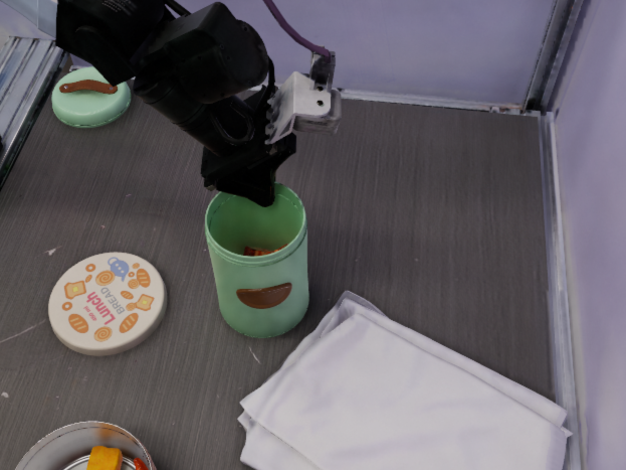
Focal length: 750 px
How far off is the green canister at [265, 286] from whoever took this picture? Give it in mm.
769 millimeters
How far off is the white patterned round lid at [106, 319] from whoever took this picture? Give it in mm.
853 millimeters
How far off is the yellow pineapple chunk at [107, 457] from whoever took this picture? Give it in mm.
740 millimeters
